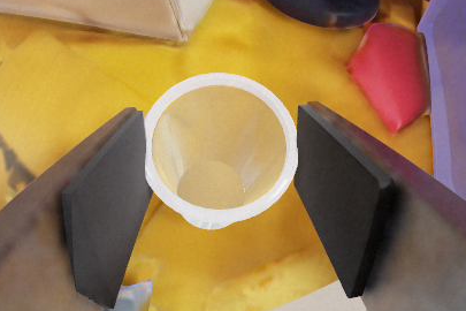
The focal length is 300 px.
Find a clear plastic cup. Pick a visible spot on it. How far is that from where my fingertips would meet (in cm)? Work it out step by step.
Where the fingertips would meet: at (223, 149), depth ≈ 9.3 cm
Clear plastic cup: at (235, 121), depth ≈ 11.6 cm
Forward = object depth - fingertip depth = 11.6 - 9.3 = 2.3 cm
Right of the fingertips ≈ 0.4 cm
Down from the fingertips ≈ -0.9 cm
Total distance = √(forward² + right² + down²) = √(2.3² + 0.4² + (-0.9)²) = 2.5 cm
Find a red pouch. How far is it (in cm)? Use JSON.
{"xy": [377, 58], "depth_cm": 18.6}
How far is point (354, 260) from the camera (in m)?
0.048
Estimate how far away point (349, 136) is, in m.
0.060
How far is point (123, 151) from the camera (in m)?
0.067
